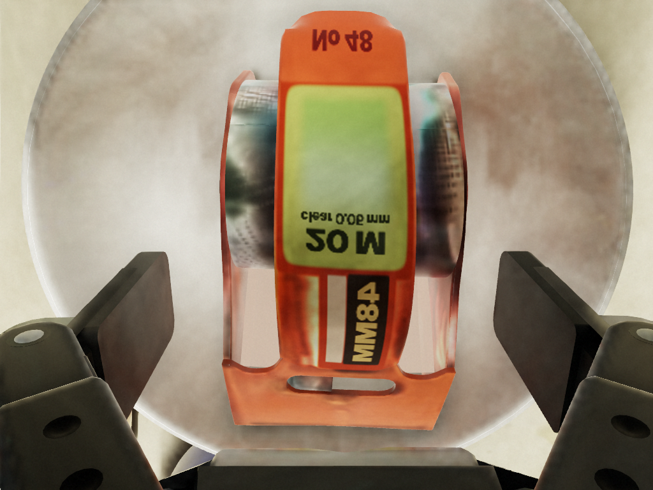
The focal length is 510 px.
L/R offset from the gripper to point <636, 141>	Right 3.8 in.
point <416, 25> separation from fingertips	2.7 in.
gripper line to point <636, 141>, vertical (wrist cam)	Up 1.1 in.
